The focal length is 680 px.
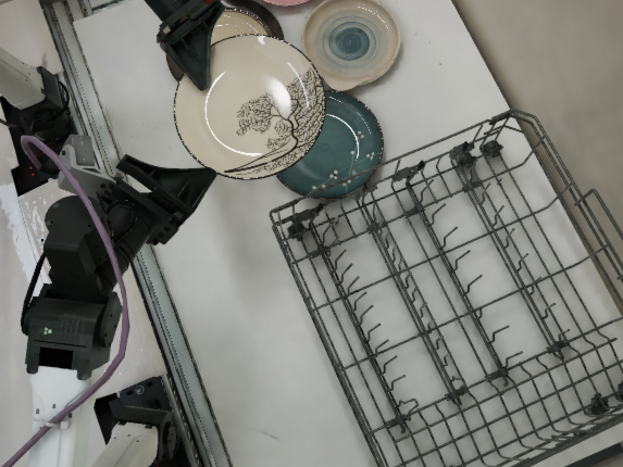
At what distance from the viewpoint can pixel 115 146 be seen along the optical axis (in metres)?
1.302

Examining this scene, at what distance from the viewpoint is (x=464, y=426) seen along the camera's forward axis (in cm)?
113.4

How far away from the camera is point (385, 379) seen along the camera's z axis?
1.118 m

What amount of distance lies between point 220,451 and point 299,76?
0.627 meters

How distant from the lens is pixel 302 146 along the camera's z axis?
0.946 metres

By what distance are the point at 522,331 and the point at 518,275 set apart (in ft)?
0.329

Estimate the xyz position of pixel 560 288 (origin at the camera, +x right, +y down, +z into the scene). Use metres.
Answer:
(0.432, 0.095, 1.188)

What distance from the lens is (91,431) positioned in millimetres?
1138

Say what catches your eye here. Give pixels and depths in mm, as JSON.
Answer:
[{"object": "beige shallow dish", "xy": [353, 22], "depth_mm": 1322}, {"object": "cream plate", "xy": [235, 130], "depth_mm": 966}, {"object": "grey wire dish rack", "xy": [599, 402], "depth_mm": 1101}]

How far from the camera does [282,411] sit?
1.148m

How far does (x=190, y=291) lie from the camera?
47.47 inches

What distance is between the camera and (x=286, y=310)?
1.192 metres

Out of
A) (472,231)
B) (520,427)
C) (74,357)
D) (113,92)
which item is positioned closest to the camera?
(74,357)

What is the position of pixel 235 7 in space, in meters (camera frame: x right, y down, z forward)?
(-0.148, -0.440, 1.327)

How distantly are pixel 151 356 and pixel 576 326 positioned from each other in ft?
2.385

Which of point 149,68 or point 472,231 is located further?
point 149,68

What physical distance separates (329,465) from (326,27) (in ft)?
2.635

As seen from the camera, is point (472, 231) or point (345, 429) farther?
point (472, 231)
